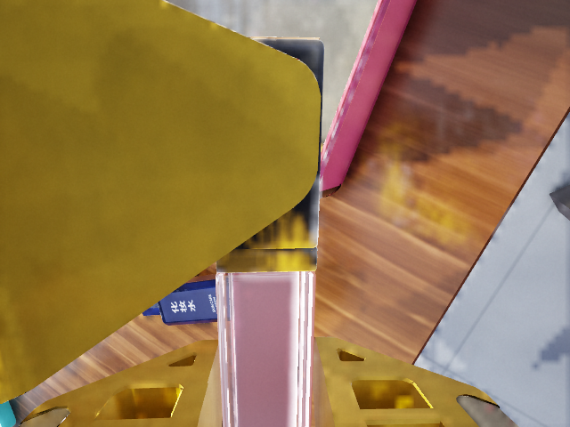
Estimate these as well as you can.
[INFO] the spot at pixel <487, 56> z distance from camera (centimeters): 18.7
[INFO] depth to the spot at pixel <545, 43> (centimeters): 17.8
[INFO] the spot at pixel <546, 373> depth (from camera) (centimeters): 89.5
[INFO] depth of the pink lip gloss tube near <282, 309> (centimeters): 7.2
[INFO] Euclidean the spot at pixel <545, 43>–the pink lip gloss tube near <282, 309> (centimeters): 18.2
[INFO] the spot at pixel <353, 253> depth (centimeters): 23.1
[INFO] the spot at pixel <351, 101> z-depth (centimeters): 16.8
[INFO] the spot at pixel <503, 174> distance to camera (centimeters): 19.4
